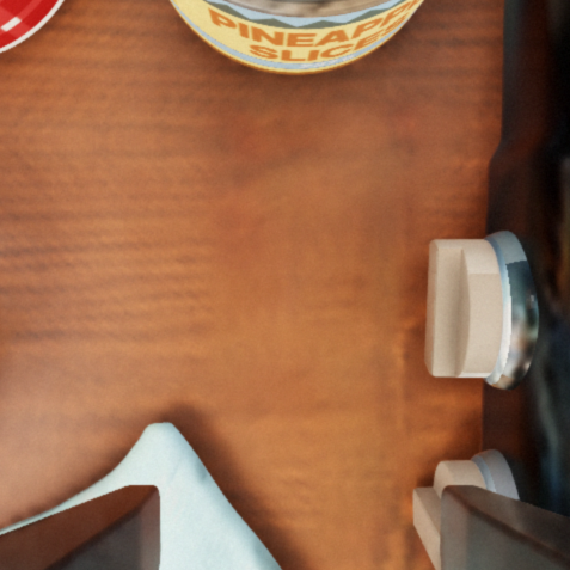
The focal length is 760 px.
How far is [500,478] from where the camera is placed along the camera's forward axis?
0.520 feet

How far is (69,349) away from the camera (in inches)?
7.04

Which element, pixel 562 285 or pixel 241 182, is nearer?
pixel 562 285

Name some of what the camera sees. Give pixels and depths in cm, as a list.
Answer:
- stove knob [455,348]: 15.9 cm

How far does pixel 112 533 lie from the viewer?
2.95 inches

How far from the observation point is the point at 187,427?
0.181 meters

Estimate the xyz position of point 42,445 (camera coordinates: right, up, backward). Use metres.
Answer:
(-0.058, -0.038, -0.181)

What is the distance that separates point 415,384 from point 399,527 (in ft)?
0.116

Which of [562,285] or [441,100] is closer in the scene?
[562,285]

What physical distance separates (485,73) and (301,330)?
0.073 m

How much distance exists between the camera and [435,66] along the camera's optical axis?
17.4 cm

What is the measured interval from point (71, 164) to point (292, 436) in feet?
0.270

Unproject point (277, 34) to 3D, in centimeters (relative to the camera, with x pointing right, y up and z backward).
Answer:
(-0.1, 4.4, -13.3)

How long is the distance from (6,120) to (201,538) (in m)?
0.104

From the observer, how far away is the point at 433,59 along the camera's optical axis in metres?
0.174

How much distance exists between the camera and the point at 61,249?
176 mm

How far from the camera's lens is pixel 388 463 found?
184mm
